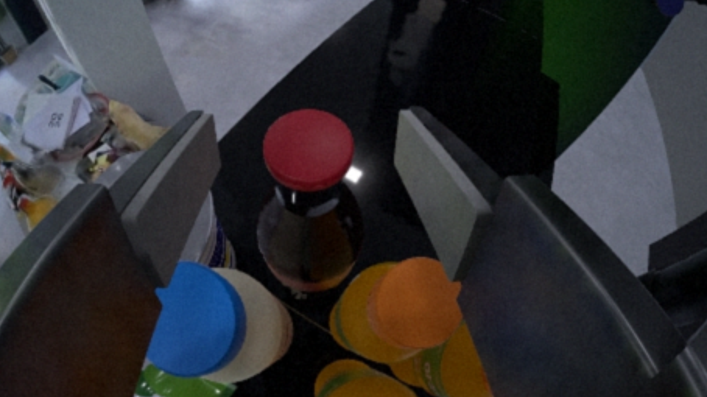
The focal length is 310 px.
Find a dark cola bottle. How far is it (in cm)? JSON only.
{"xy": [323, 221], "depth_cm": 11.3}
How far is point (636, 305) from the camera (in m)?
0.02
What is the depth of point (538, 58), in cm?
43.0
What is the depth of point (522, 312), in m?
0.03
